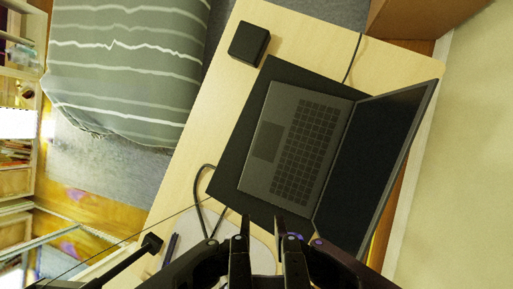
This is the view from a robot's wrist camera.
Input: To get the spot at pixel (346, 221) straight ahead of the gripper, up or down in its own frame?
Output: down
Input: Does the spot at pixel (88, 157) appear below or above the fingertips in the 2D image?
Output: Above.
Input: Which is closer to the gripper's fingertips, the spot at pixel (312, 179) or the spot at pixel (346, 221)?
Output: spot at pixel (346, 221)
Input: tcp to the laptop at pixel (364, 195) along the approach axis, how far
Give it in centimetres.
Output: 12.9
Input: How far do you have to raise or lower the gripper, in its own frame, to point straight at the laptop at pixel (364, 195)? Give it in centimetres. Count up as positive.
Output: -1.6
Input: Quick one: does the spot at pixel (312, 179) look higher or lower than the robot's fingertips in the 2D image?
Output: Higher.
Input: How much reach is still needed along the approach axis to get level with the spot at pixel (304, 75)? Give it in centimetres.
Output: 34.8
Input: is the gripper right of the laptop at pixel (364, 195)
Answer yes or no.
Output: No.
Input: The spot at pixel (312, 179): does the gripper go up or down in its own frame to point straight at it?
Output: down
